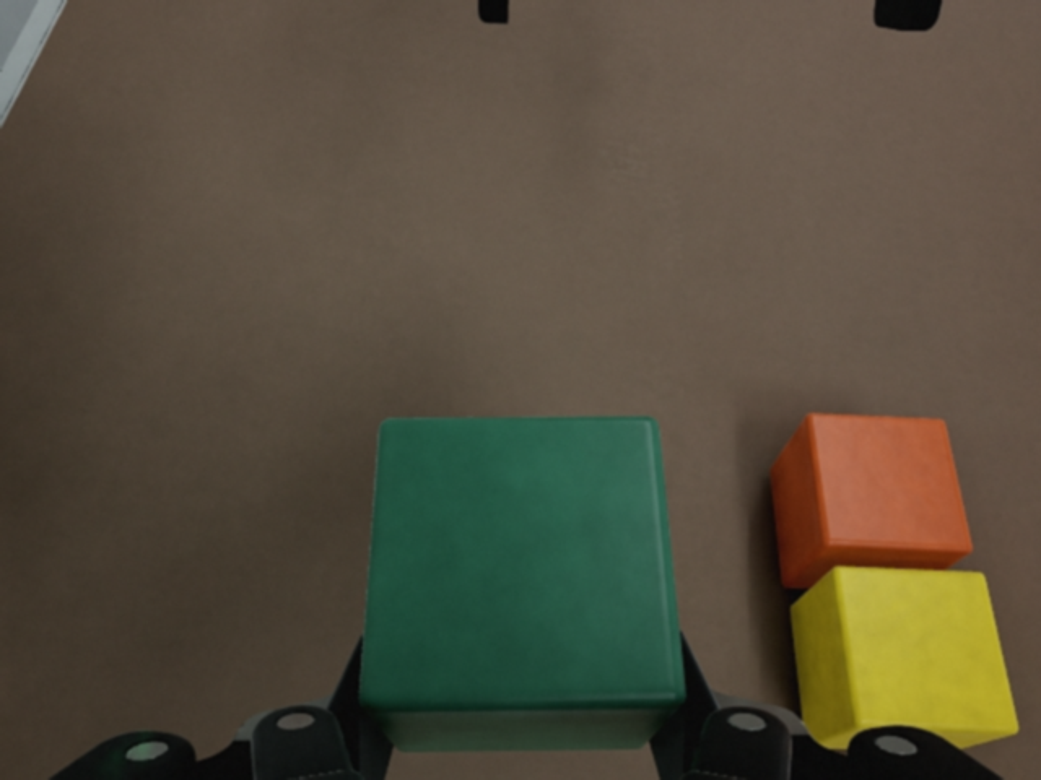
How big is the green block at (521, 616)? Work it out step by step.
Physical size ~ 6.1 cm
Edge pixels: (520, 417), (523, 750)
Size in pixels = sqrt((523 - 520)**2 + (750 - 417)**2) = 333 px
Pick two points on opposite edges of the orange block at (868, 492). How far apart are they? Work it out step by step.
Physical size ~ 6.5 cm
Edge pixels: (774, 505), (957, 480)
Size in pixels = sqrt((957 - 774)**2 + (505 - 480)**2) = 185 px
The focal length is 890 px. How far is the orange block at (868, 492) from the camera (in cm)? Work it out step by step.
Distance from the camera = focal length * physical size / size in pixels = 890 * 6.5 / 185 = 31.3 cm
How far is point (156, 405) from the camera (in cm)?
36.3
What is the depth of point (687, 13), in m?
0.488
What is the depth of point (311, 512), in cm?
34.3
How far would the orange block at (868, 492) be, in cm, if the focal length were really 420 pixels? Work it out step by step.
Distance from the camera = focal length * physical size / size in pixels = 420 * 6.5 / 185 = 14.8 cm
